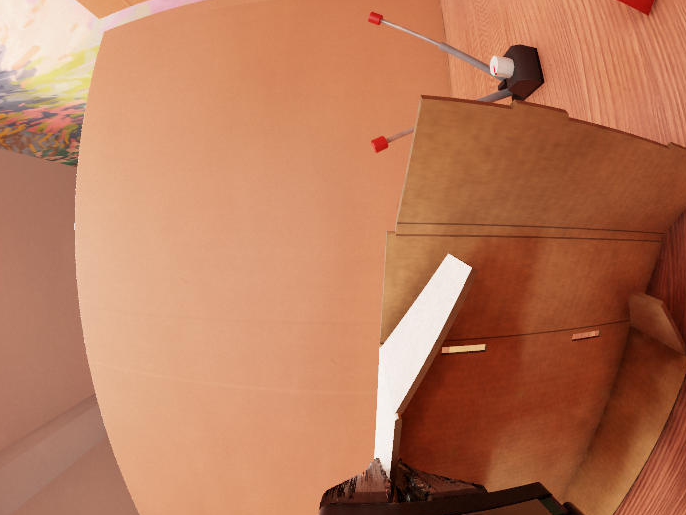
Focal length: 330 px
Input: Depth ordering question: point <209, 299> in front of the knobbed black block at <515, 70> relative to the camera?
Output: nope
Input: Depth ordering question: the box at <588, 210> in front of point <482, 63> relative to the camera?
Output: yep
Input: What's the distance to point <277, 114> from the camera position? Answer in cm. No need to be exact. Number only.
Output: 57
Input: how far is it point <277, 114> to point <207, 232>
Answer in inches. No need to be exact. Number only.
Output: 10
